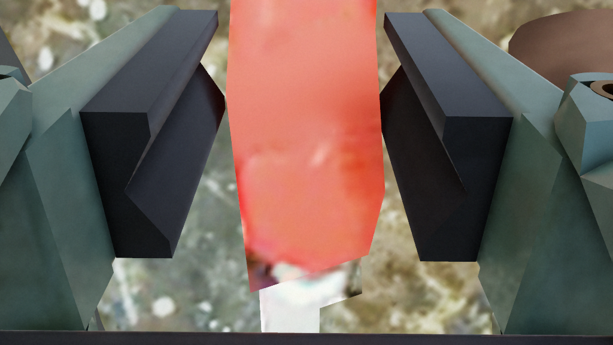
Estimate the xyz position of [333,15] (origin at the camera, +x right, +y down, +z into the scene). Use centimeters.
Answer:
(0.5, -3.0, 9.3)

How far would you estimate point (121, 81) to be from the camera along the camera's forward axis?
0.06 metres

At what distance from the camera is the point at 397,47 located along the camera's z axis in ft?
0.27

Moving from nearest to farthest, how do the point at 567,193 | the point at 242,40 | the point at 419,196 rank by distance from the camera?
the point at 567,193 < the point at 419,196 < the point at 242,40

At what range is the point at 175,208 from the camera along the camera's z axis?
6.7 cm

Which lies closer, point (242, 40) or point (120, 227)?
point (120, 227)

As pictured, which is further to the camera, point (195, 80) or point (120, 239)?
point (195, 80)

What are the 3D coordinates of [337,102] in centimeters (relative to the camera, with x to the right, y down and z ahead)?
(0.6, -1.4, 9.4)

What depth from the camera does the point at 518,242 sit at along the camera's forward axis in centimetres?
5.2

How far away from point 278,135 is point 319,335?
70 mm

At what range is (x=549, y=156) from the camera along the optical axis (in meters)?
0.04

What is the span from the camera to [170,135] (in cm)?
7.5

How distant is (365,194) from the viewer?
94 mm

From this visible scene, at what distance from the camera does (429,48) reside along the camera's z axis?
0.07 m

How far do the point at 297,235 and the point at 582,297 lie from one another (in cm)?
5.3

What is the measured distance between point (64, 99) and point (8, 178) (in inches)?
0.53
